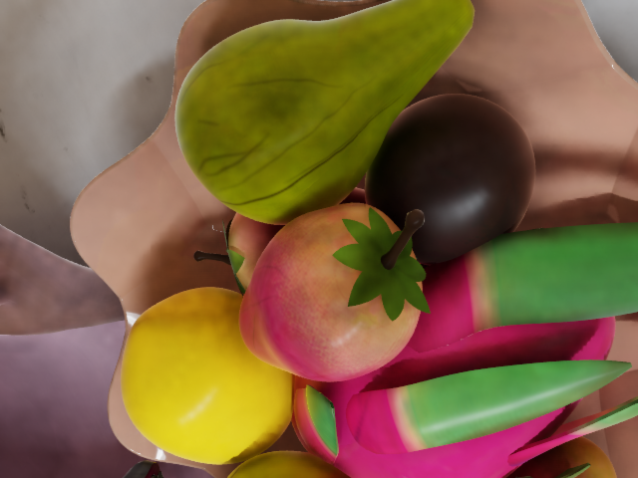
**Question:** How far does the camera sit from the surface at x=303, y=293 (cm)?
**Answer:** 13.4 centimetres

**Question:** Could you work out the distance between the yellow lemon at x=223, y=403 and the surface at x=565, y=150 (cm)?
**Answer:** 15.1 centimetres

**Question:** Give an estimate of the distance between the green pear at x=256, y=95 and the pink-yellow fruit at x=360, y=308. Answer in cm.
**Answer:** 6.3 centimetres

